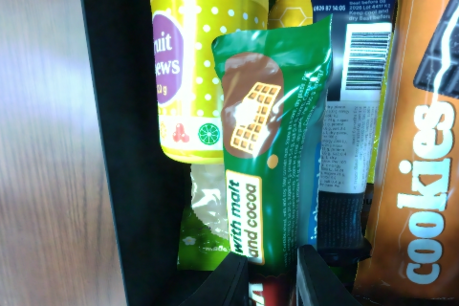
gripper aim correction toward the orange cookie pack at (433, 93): right by 6 cm and up by 5 cm
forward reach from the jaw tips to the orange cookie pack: 4 cm
